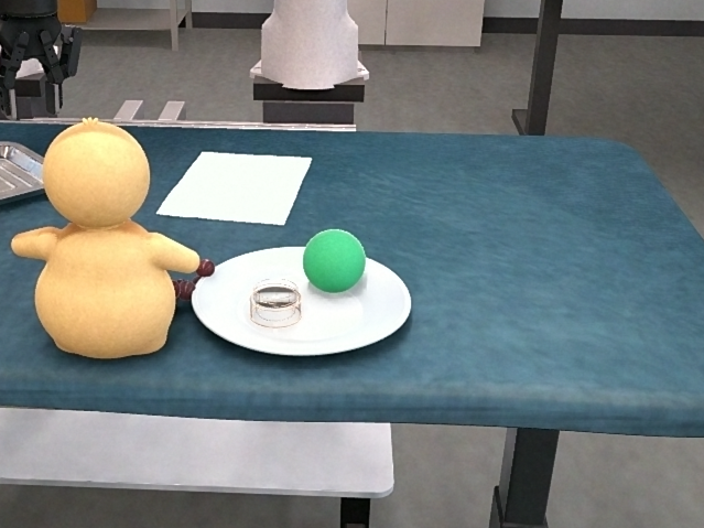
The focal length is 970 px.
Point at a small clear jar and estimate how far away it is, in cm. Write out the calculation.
Position in the image: (256, 312)
Edges: (250, 310), (300, 310)
Size in pixels = 300 - 250 = 50 px
True size ≈ 4.6 cm
Depth = focal length * true size / size in pixels = 970 * 4.6 / 50 = 89.2 cm
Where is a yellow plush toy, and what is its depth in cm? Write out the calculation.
Position in the image: (88, 271)
Edges: (47, 151), (152, 351)
Size in pixels = sqrt((152 - 47)^2 + (351 - 151)^2) = 226 px
True size ≈ 18.9 cm
Depth = focal length * true size / size in pixels = 970 * 18.9 / 226 = 81.1 cm
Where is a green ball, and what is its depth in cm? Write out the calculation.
Position in the image: (326, 270)
Edges: (311, 238), (356, 283)
Size in pixels = sqrt((356 - 311)^2 + (283 - 238)^2) = 64 px
True size ≈ 5.9 cm
Depth = focal length * true size / size in pixels = 970 * 5.9 / 64 = 89.4 cm
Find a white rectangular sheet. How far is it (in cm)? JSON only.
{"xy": [237, 181], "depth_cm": 119.3}
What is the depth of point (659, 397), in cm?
79.0
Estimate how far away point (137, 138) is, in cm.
133.5
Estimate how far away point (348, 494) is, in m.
1.549
